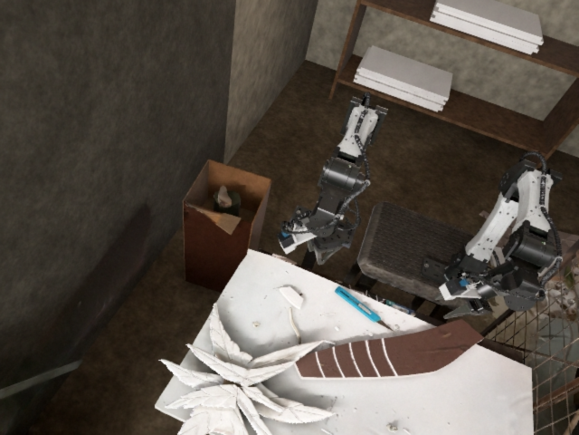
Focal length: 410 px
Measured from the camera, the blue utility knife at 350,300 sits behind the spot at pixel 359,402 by 0.17 metres.
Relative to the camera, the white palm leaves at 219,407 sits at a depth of 0.89 metres.
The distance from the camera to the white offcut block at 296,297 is 1.12 metres.
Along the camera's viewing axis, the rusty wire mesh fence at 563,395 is 0.99 metres out.
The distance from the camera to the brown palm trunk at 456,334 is 1.13 metres.
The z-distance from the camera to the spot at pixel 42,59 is 0.79 metres.
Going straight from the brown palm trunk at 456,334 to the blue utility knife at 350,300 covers 0.31 metres.
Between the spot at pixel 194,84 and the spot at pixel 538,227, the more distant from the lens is the spot at pixel 194,84.
